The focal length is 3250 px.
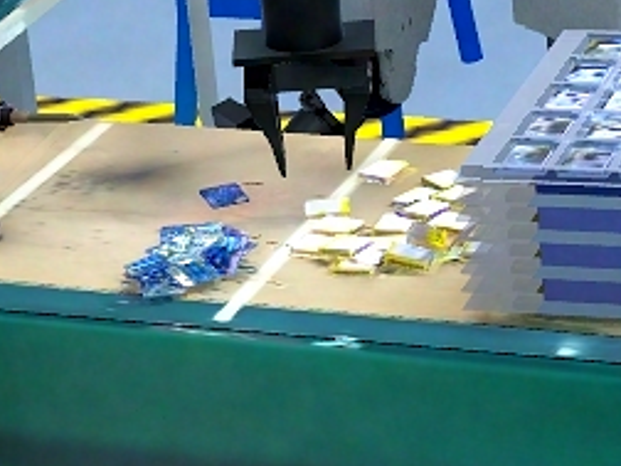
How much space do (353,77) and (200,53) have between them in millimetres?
1096

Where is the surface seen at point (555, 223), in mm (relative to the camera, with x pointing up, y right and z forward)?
(7, 162, 2153)

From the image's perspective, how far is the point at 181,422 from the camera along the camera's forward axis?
2080 mm

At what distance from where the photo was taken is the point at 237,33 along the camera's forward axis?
2.35m

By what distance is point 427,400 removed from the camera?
2.08m

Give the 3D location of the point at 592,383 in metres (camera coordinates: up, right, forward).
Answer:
(-0.096, 0.180, 2.078)

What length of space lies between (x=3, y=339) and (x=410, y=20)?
85.2 centimetres

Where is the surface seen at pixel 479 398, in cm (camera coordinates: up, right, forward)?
(-10.5, 10.7, 207.3)

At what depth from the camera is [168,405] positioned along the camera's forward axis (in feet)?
6.91

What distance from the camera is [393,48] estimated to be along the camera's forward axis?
9.757 feet

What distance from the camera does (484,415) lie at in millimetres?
2049

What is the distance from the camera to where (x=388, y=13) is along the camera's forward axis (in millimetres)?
2956

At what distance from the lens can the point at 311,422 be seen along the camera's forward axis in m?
2.06

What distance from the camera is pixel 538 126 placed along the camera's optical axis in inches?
86.61
